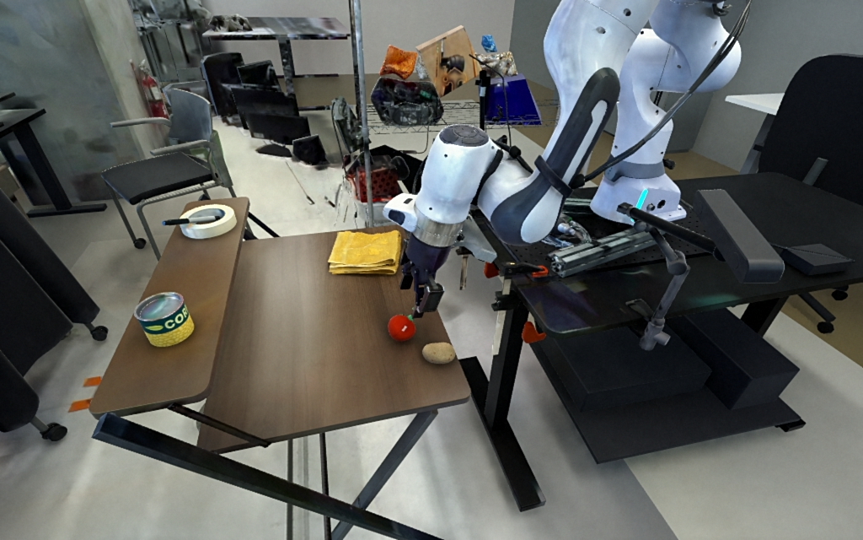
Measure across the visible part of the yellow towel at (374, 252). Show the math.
Actual span ≈ 17.5 cm
Opposite edges: (332, 252), (400, 252)
Span in pixels = 400 - 332 = 68 px
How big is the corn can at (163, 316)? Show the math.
Actual span ≈ 8.5 cm
Opposite edges: (153, 295), (177, 343)
Span in pixels = √((177 - 153)² + (343 - 295)²) = 54 px
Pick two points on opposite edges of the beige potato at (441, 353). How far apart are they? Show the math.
Actual span ≈ 6.1 cm
Opposite edges: (422, 353), (454, 353)
Span in pixels = 454 - 422 = 32 px
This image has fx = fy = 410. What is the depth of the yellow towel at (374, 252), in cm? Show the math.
Distance from the camera = focal length · actual span / span in pixels = 410 · 17.5 / 68 = 105.5 cm
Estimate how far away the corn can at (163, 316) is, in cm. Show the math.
Distance from the camera = focal length · actual span / span in pixels = 410 · 8.5 / 54 = 64.5 cm
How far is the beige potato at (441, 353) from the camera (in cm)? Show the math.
Distance from the camera = focal length · actual span / span in pixels = 410 · 6.1 / 32 = 78.2 cm
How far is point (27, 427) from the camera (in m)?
1.436
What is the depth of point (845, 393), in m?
1.632
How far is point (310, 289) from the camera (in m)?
0.958
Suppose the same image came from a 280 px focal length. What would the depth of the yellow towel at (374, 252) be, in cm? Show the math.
Distance from the camera = focal length · actual span / span in pixels = 280 · 17.5 / 68 = 72.1 cm
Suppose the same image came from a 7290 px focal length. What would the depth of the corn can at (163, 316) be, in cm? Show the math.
Distance from the camera = focal length · actual span / span in pixels = 7290 · 8.5 / 54 = 1147.5 cm
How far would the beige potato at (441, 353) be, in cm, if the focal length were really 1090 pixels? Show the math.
Distance from the camera = focal length · actual span / span in pixels = 1090 · 6.1 / 32 = 207.8 cm
